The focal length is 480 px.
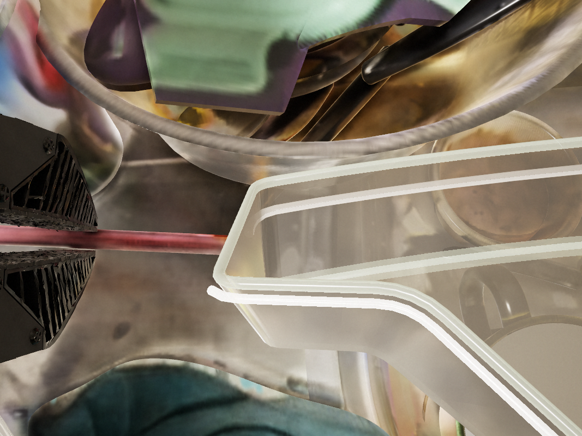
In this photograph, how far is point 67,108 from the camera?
0.195 meters

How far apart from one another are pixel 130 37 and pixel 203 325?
0.128 meters

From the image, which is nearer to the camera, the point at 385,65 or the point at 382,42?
the point at 385,65

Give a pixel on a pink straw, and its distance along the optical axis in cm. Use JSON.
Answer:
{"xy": [46, 236], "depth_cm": 18.6}

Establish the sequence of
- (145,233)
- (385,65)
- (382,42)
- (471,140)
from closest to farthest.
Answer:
(145,233) → (385,65) → (382,42) → (471,140)

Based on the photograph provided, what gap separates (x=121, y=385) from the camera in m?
0.190

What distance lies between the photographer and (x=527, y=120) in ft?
1.021

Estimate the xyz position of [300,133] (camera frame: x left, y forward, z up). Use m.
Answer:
(-0.005, 0.258, 0.045)

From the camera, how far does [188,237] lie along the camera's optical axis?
0.614 ft

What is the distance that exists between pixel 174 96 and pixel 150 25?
0.030 meters

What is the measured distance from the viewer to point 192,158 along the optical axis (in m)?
0.230

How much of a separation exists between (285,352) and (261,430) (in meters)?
0.046

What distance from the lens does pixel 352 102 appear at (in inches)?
9.84

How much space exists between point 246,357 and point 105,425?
0.065 meters

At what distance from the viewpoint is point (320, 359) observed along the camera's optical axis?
0.713 feet

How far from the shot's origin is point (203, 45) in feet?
0.536

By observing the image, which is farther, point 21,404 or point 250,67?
point 21,404

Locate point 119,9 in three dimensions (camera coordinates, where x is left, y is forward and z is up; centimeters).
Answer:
(6.5, 18.2, 7.9)
